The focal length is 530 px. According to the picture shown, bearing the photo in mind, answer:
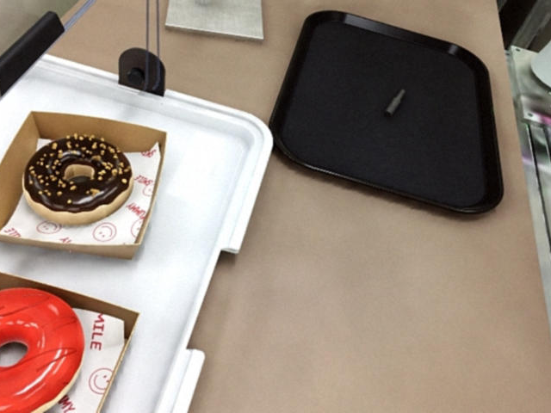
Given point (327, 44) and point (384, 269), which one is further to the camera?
point (327, 44)

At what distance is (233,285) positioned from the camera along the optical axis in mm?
450

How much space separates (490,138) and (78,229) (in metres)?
0.486

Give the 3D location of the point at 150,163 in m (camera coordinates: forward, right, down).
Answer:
(0.498, -0.119, -0.041)

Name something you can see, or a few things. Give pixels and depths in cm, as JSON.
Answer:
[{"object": "red donut", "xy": [62, 346], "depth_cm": 34.2}, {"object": "black tray", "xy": [336, 114], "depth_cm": 63.0}, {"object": "chocolate donut", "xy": [111, 173], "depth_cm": 45.3}]

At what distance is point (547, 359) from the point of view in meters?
0.468

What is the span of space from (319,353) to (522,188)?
340 millimetres

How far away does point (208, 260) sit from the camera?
0.454 m

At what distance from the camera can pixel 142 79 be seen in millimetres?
529

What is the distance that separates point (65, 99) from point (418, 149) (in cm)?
39.9

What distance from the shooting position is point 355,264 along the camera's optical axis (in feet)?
1.615

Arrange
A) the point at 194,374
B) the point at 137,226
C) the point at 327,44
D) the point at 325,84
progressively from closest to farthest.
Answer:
the point at 194,374, the point at 137,226, the point at 325,84, the point at 327,44

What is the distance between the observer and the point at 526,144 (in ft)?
2.968

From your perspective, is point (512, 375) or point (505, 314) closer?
point (512, 375)

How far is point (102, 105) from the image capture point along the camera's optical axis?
559 mm

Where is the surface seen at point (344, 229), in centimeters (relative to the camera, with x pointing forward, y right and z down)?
(51.8, 6.8, 2.2)

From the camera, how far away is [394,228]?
1.748ft

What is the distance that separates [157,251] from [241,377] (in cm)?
13.0
